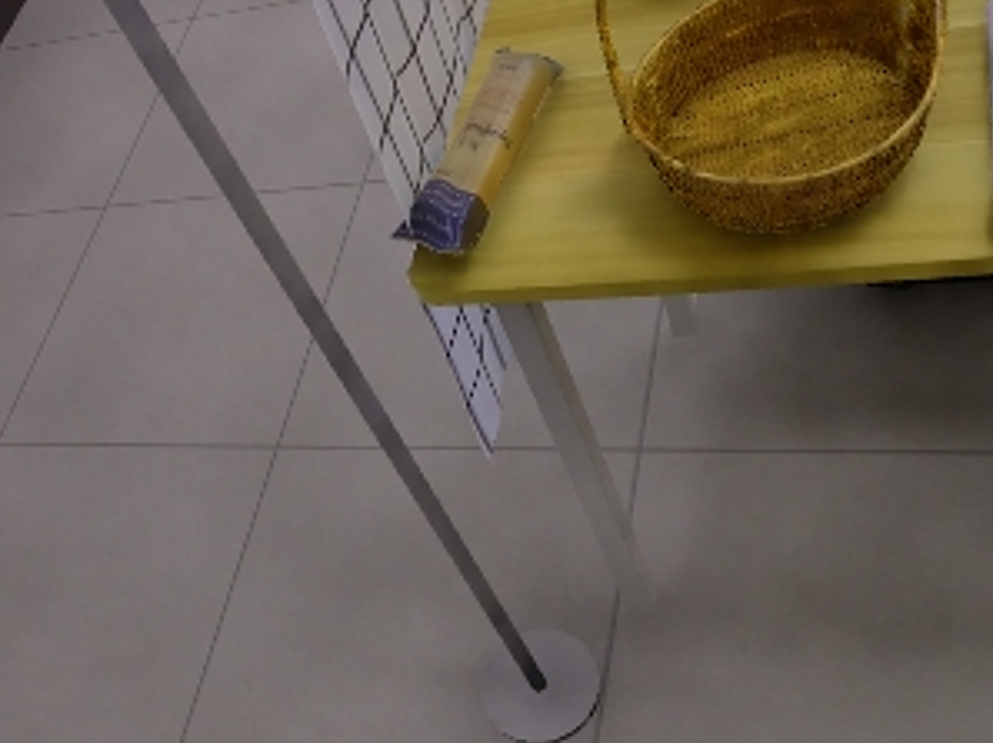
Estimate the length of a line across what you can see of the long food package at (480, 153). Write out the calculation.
True size ≈ 6.2 cm
Edge pixels: (453, 140), (512, 169)
Size in the image = sqrt((512 - 453)^2 + (169 - 140)^2) = 66 px
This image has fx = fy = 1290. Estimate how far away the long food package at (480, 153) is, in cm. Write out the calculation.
Distance from the camera = focal length * true size / size in the image = 1290 * 6.2 / 66 = 121.2 cm
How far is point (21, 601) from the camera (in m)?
2.145
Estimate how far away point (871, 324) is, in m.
1.844
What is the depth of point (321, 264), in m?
2.355
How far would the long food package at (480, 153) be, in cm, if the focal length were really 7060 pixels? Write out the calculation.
Distance from the camera = focal length * true size / size in the image = 7060 * 6.2 / 66 = 663.2 cm
